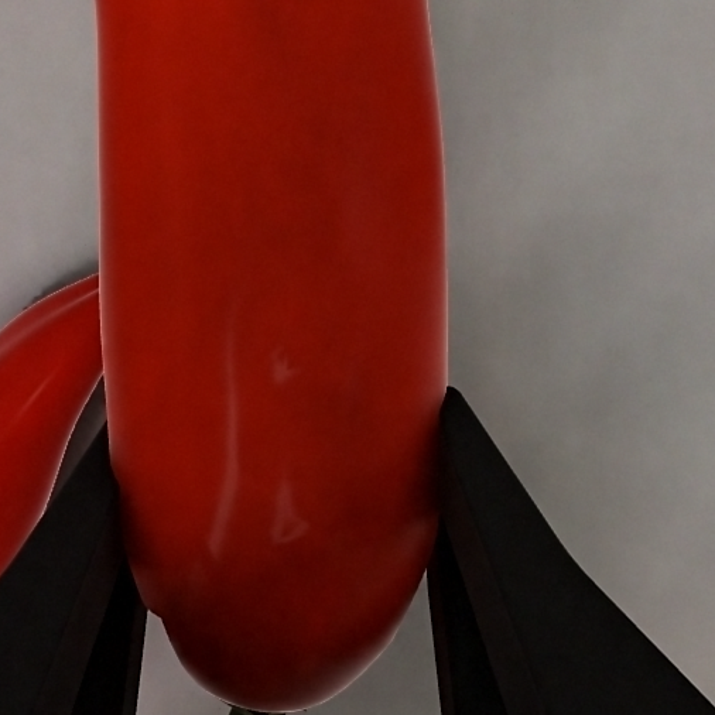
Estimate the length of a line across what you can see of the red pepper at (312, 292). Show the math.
Physical span ≈ 3.9 cm
Edges: (100, 302), (447, 286)
Span in pixels = √((447 - 100)² + (302 - 286)²) = 347 px
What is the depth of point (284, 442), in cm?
9.6
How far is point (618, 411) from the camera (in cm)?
18.8
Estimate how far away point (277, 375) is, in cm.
9.6
